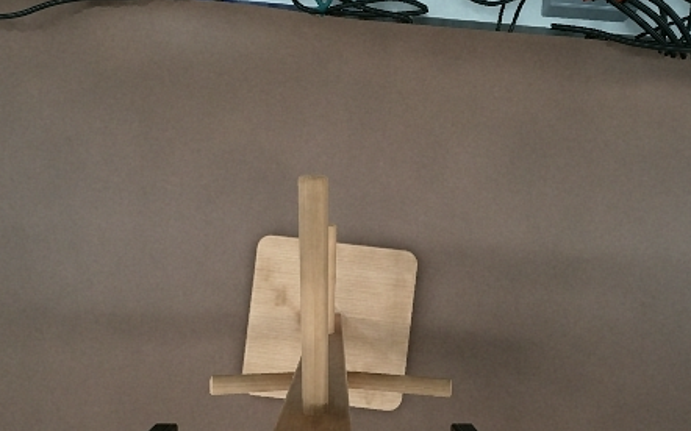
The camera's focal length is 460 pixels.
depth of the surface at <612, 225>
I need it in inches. 18.9
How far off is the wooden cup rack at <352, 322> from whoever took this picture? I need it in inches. 17.8
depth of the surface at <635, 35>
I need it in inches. 19.9
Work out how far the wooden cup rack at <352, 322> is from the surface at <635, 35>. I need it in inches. 16.6
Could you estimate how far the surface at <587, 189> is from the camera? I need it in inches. 19.0
